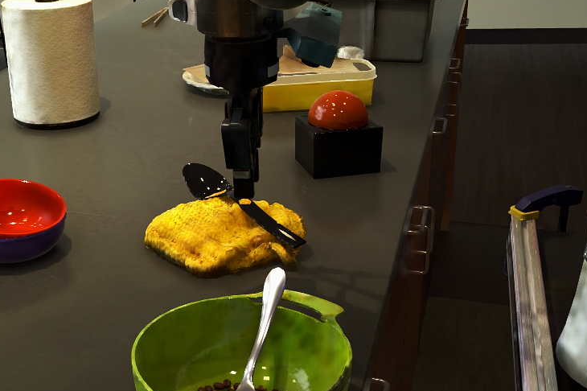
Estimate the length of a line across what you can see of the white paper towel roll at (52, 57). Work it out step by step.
Actual size ≈ 15.8 cm
Edges: (7, 61), (96, 54)
Size in pixels = √((96 - 7)² + (61 - 54)²) = 89 px
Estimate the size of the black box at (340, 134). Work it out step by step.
Actual size ≈ 13.7 cm
Edges: (295, 134), (382, 134)
Size in pixels = 382 - 295 = 87 px
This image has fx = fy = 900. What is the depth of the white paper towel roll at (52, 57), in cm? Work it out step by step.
Depth = focal length · actual size / size in pixels = 900 · 15.8 / 89 = 159.8 cm
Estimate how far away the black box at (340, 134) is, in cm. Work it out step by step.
Depth = focal length · actual size / size in pixels = 900 · 13.7 / 87 = 141.7 cm
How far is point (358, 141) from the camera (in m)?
1.332
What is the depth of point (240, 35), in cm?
87.2
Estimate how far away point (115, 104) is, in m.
1.736
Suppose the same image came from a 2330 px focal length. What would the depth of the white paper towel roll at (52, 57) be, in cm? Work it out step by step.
Depth = focal length · actual size / size in pixels = 2330 · 15.8 / 89 = 413.6 cm
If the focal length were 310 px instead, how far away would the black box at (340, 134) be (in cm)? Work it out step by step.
Depth = focal length · actual size / size in pixels = 310 · 13.7 / 87 = 48.8 cm
